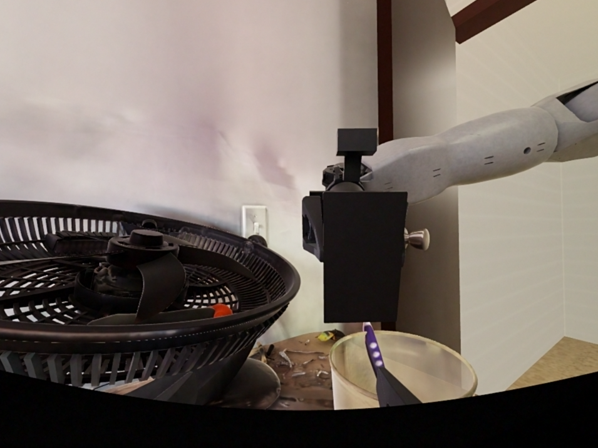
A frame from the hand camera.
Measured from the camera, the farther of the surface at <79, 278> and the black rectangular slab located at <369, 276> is the surface at <79, 278>.
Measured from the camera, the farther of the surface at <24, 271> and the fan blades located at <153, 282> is the surface at <24, 271>.
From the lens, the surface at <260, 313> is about 24 centimeters away.
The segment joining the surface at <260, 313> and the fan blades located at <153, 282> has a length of 14 centimeters.
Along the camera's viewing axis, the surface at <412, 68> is 76 centimeters out.
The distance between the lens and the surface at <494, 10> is 116 centimeters.
